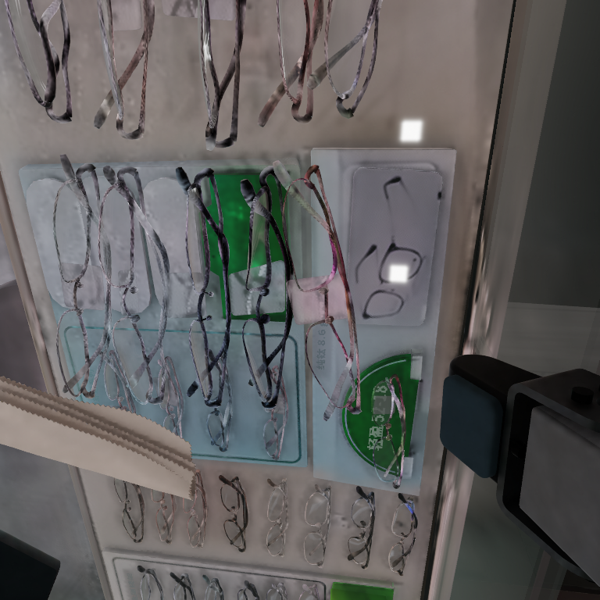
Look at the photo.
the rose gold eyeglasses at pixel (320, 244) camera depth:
0.219 m
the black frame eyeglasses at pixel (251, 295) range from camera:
0.241 m
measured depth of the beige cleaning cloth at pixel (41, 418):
0.281 m
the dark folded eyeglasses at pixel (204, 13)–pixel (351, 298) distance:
0.144 m
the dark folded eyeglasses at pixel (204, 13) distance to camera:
0.178 m
